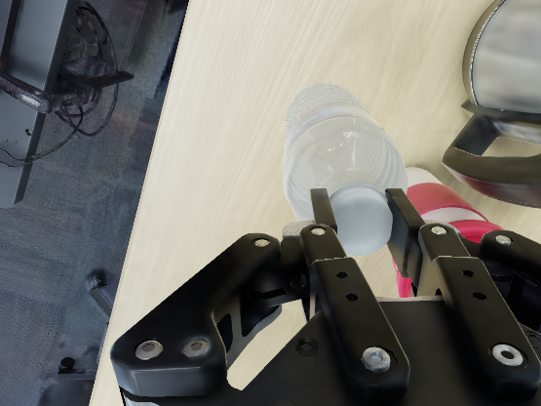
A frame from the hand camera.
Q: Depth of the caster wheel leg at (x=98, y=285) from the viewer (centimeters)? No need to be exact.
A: That's 146 cm.
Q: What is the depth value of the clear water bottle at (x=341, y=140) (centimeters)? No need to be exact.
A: About 18 cm.
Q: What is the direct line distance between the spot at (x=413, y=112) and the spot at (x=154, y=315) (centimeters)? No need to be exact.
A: roughly 36 cm
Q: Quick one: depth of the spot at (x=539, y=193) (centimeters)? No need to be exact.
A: The camera is 24 cm from the spot at (x=539, y=193).
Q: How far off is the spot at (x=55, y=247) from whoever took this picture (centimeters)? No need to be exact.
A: Around 148 cm.
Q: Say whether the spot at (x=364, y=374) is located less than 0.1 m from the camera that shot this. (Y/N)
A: Y
